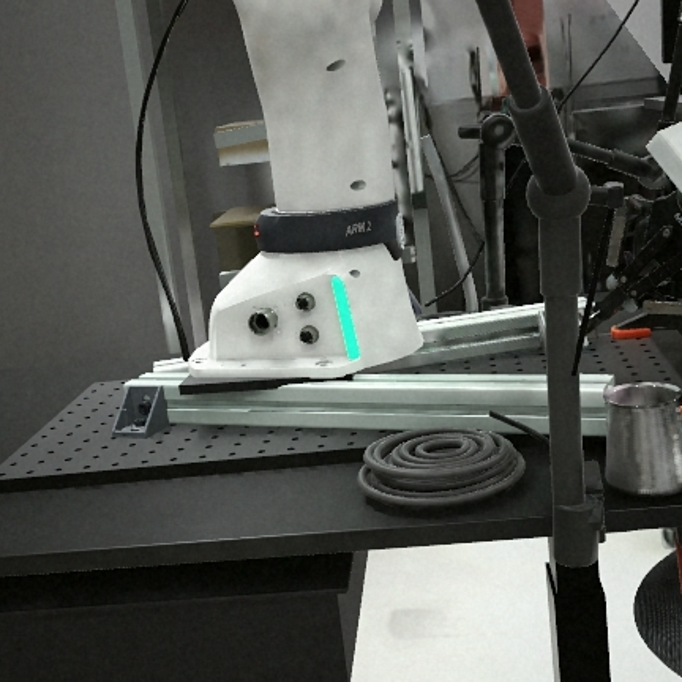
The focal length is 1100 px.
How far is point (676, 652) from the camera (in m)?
1.035
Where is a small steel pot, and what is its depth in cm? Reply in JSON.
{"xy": [643, 412], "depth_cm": 74.8}
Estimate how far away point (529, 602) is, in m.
2.259
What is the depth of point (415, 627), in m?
2.205
